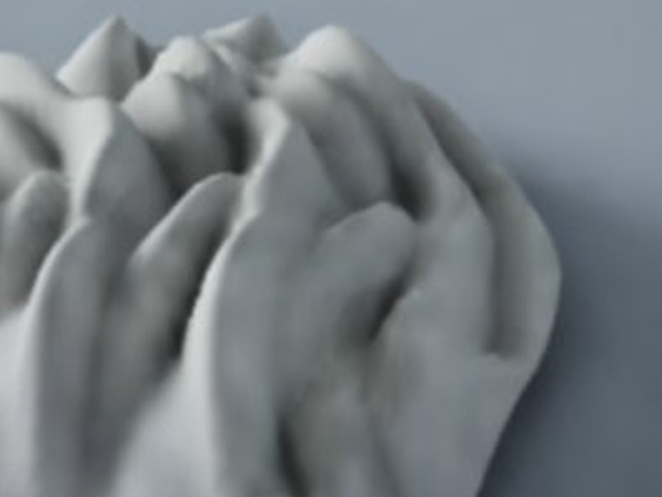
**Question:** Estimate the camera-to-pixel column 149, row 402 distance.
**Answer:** 0.298 metres

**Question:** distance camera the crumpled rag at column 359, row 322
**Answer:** 0.311 metres

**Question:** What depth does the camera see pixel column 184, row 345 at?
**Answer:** 0.295 metres

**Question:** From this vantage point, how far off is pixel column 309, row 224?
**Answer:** 0.316 metres

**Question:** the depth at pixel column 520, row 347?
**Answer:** 0.344 metres

